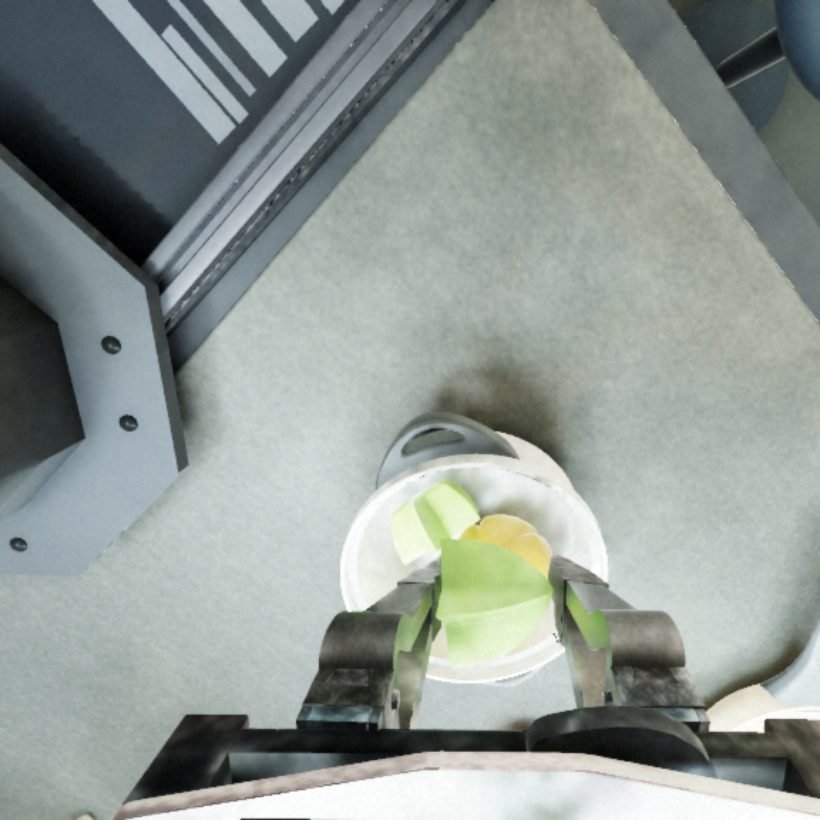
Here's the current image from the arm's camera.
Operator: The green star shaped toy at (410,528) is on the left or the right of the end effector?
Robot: Left
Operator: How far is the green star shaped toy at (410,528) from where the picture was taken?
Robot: 25.7 centimetres
